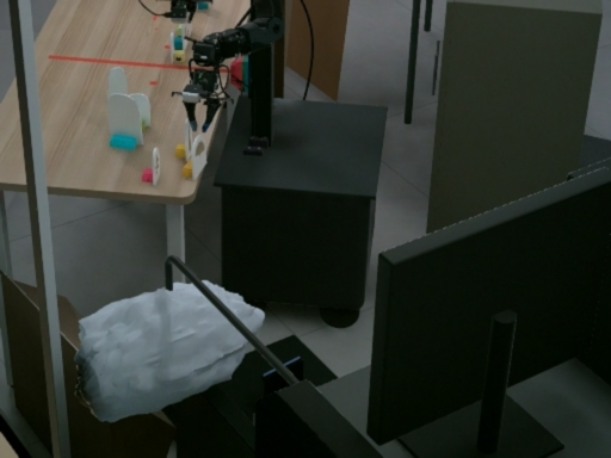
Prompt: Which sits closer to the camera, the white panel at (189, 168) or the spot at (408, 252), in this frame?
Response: The spot at (408, 252).

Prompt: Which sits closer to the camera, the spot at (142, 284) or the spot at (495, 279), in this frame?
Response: The spot at (495, 279).

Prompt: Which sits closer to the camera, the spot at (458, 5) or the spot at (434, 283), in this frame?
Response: The spot at (434, 283).

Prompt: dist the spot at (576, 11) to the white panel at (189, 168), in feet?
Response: Roughly 3.7 feet.

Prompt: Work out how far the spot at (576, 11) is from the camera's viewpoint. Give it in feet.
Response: Roughly 13.2 feet.

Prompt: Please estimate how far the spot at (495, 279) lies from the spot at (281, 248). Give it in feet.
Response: Roughly 6.6 feet.

